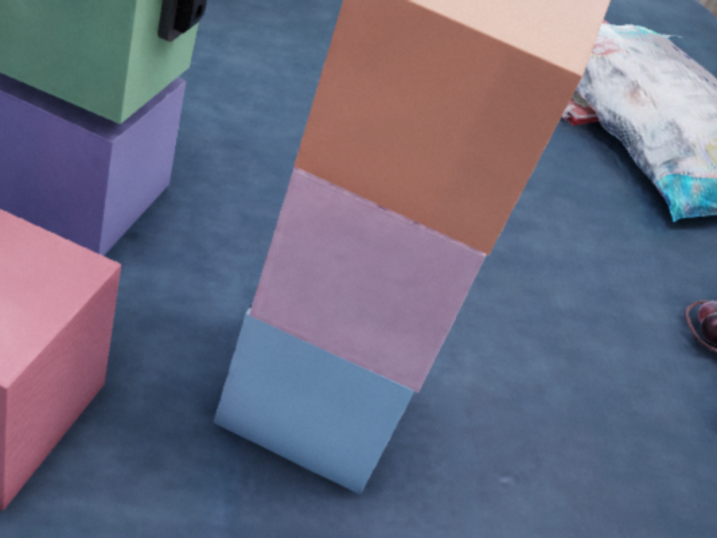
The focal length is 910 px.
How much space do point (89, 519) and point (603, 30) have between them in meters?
0.555

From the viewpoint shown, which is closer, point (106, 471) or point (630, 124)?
point (106, 471)

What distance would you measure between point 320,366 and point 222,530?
7.4cm

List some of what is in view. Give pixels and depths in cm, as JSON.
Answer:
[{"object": "mauve cube", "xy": [326, 283], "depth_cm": 32.2}, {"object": "light blue cube", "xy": [310, 425], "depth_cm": 36.7}]

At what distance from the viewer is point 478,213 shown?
289 millimetres

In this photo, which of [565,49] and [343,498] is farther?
[343,498]

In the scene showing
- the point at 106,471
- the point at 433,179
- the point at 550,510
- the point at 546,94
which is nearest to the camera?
the point at 546,94

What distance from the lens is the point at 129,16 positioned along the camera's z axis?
0.358 m

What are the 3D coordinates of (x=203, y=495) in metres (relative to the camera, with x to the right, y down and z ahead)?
(-0.061, 0.089, 0.359)

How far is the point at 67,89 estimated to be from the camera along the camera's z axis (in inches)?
15.26

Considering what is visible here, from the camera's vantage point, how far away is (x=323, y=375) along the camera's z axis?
349 mm

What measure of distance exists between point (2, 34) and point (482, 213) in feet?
0.740

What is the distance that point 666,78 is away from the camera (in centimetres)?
67.7

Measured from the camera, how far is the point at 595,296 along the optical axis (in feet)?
1.740

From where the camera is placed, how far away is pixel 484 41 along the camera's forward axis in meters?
0.256

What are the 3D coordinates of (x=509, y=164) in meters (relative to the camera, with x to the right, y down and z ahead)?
(0.046, -0.032, 0.275)

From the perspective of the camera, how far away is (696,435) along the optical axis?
466 mm
